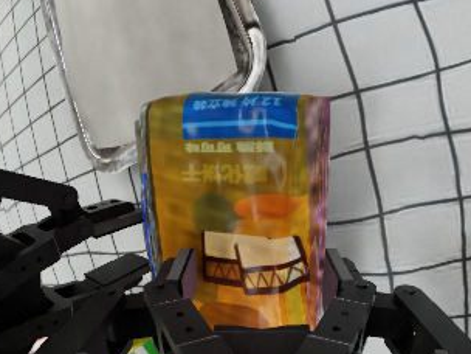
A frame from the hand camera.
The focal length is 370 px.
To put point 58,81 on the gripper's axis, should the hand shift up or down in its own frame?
up
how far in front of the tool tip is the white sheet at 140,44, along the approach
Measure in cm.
about 10.8 centimetres
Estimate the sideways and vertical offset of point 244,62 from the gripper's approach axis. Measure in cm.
0.8 centimetres to the left; 10.4 centimetres up
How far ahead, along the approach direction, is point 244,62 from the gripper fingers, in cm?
about 7.4 centimetres
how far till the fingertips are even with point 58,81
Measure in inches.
about 6.8 inches
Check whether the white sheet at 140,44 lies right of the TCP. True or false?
false
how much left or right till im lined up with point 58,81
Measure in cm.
19.2 centimetres to the left
